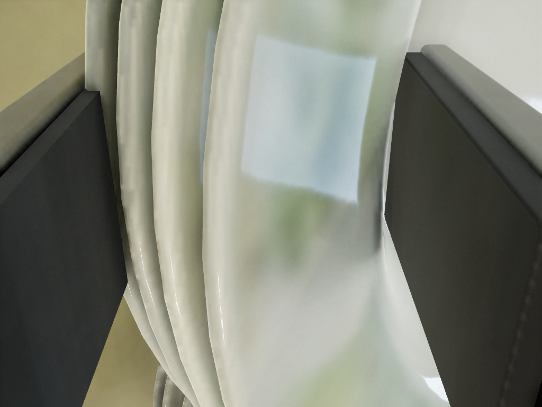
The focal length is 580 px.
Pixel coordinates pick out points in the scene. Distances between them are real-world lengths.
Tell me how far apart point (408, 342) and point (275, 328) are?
4.6 centimetres

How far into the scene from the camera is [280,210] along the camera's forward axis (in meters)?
0.060

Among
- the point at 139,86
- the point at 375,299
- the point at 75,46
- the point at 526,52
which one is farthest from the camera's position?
the point at 75,46

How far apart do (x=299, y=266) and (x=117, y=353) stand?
296mm

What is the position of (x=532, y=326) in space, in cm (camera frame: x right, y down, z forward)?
(2.0, 1.0, 4.5)

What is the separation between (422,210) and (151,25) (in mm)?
39

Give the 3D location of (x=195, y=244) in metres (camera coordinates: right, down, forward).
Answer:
(-0.008, 0.005, 0.065)

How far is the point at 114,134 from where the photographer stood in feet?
0.241

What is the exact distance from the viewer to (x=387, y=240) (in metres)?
0.118

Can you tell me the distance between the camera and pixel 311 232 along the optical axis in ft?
0.217

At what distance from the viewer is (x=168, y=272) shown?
65 millimetres

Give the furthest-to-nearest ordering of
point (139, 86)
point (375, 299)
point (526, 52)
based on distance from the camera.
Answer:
point (526, 52) > point (375, 299) > point (139, 86)

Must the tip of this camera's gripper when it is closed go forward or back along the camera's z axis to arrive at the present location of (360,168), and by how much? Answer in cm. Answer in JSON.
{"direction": "back", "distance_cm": 2.3}

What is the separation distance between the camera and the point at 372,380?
0.092 meters

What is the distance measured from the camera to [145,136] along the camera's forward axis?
6.5 cm

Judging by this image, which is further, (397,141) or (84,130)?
(397,141)

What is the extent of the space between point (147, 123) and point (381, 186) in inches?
1.29

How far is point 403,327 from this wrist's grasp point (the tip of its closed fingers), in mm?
41

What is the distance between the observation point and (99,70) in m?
0.069

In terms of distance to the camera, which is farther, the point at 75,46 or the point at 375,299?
the point at 75,46

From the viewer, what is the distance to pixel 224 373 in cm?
6.2

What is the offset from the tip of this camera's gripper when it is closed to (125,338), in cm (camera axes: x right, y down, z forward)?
(-8.3, 8.7, 24.2)

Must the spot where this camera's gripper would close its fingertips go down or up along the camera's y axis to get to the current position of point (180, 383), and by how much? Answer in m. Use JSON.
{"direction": "down", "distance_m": 0.036}

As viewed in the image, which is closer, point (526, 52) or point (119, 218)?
point (119, 218)

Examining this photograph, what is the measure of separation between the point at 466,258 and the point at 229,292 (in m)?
0.023

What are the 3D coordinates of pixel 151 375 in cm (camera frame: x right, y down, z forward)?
(-7.4, 10.6, 35.9)
